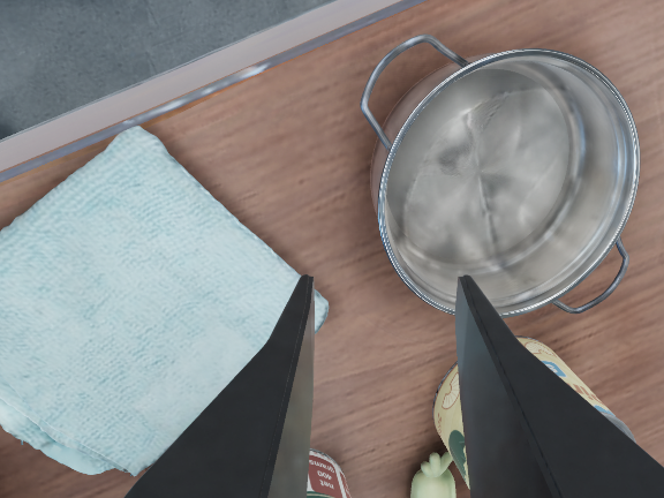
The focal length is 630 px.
Measure how much further back the silver metal pot @ x=557, y=130 is relative to the surface at x=244, y=412. Reply in plain English.
14.5 cm.
How much deeper does the surface at x=449, y=348 sit in the image than the surface at x=238, y=187? Reply in plain English.
By about 4.8 cm.
Tell me how far into the scene the surface at x=540, y=50 sits, measured from the camera. Reply in plain English.
Approximately 20.1 cm.
I want the one farther from the camera, the surface at x=604, y=48 or the surface at x=374, y=425. Reply in plain English.
The surface at x=374, y=425 is further away.
what is distance of the surface at x=658, y=276 to the camera
Reply in plain English.
Estimated at 28.8 cm.
If I drew a straight line from the silver metal pot @ x=557, y=130 to the surface at x=604, y=48, how long would it be? Reply in plain English.
~3.4 cm
